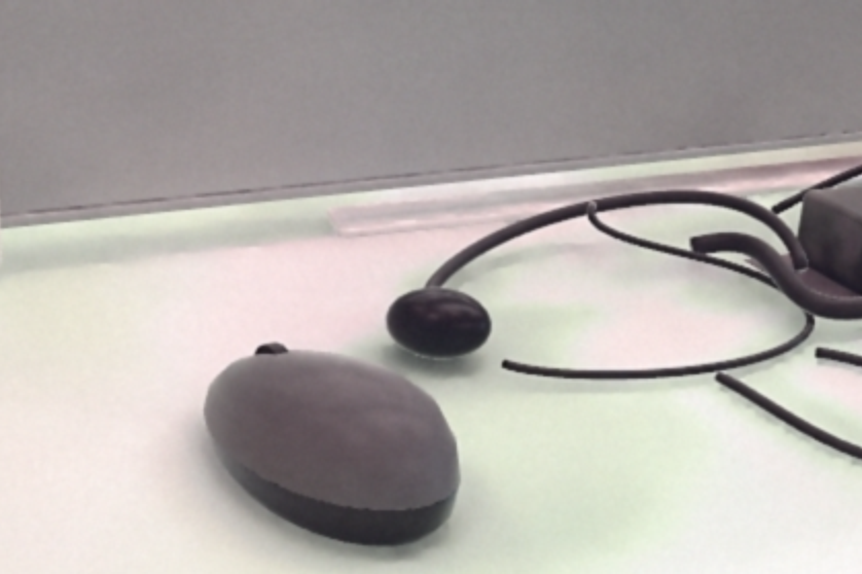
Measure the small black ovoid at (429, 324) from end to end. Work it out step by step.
True size ~ 3.7 cm
Edges: (387, 324), (491, 324)
Size in the image = 491 - 387 = 104 px
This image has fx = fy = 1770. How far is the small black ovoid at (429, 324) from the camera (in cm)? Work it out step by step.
Depth = focal length * true size / size in the image = 1770 * 3.7 / 104 = 63.0 cm
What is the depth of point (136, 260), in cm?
70.2
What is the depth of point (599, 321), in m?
0.690
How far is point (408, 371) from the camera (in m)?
0.634
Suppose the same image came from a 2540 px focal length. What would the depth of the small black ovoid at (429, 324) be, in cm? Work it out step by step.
Depth = focal length * true size / size in the image = 2540 * 3.7 / 104 = 90.4 cm
